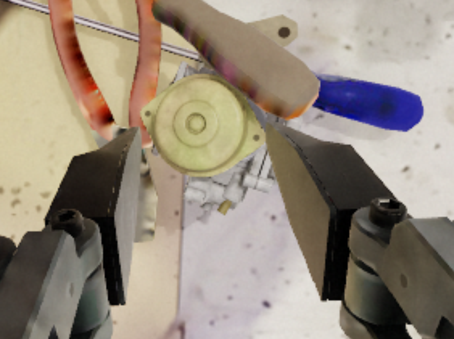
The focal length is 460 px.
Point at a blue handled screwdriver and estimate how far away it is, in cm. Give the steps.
Location: (396, 108)
Edge pixels: (362, 121), (370, 82)
Size in pixels = √((370 - 362)² + (121 - 82)²) = 40 px
Actual size ≈ 2.4 cm
Distance = focal length × actual size / size in pixels = 460 × 2.4 / 40 = 27.6 cm
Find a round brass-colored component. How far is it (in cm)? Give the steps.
Location: (222, 137)
Edge pixels: (173, 83), (230, 167)
Size in pixels = √((230 - 173)² + (167 - 83)²) = 102 px
Actual size ≈ 5.0 cm
Distance = focal length × actual size / size in pixels = 460 × 5.0 / 102 = 22.5 cm
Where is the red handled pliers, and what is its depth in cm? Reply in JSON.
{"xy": [99, 110], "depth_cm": 29.1}
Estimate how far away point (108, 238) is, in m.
0.082
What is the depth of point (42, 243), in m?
0.060
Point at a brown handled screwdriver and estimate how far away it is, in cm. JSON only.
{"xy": [243, 71], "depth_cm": 21.2}
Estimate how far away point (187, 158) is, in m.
0.225
